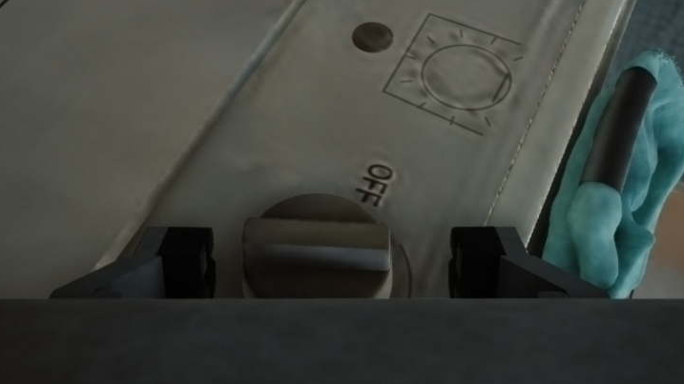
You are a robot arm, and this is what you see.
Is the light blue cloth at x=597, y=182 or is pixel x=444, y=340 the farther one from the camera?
The light blue cloth at x=597, y=182.
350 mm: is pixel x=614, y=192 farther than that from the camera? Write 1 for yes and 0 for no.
0
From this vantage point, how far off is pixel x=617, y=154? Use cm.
It's about 23.3 cm away.
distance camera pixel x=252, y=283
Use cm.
Estimated at 18.1 cm.
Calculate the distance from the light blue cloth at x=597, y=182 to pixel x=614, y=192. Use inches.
Roughly 0.2 in.
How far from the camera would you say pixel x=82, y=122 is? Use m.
The camera is 0.219 m from pixel x=82, y=122.
